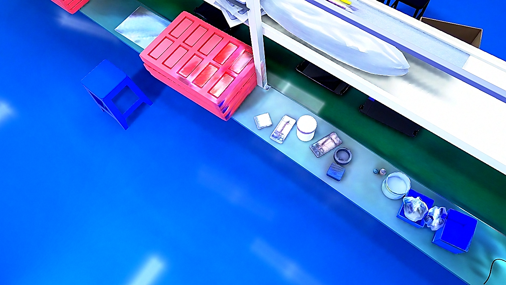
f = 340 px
Input: What depth would a depth sensor at the camera report for the tape roll at column 342, row 157, in feet? Number only.
Output: 6.2
Input: Any idea how wide the cloudy plastic jar at column 395, row 186 is, in feet? Number only.
Output: 0.5
Input: Am I right that the large blue bin at column 455, row 226 is wider than 2 ft? True or false?
Output: false
